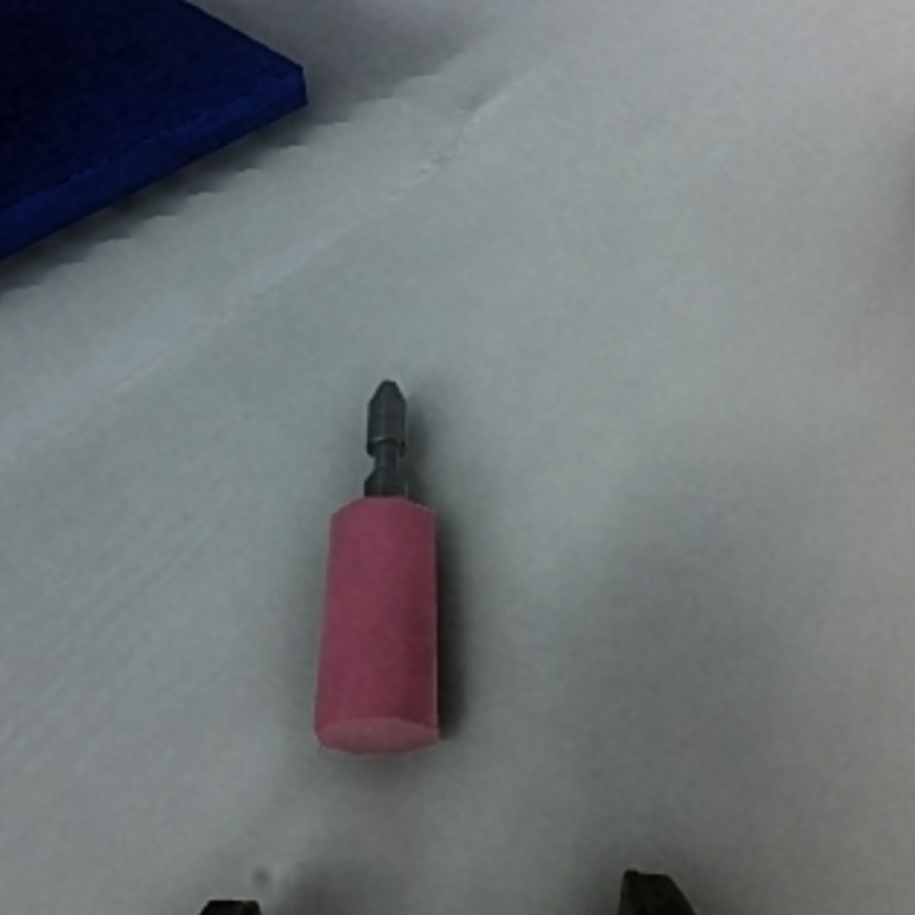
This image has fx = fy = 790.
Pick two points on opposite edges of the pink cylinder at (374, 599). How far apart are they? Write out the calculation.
Real size ≈ 5.6 cm
Edges: (374, 394), (374, 754)
Size in pixels = 754 - 394 = 360 px
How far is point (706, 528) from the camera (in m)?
0.133
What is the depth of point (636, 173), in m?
0.196
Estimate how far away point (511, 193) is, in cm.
19.0
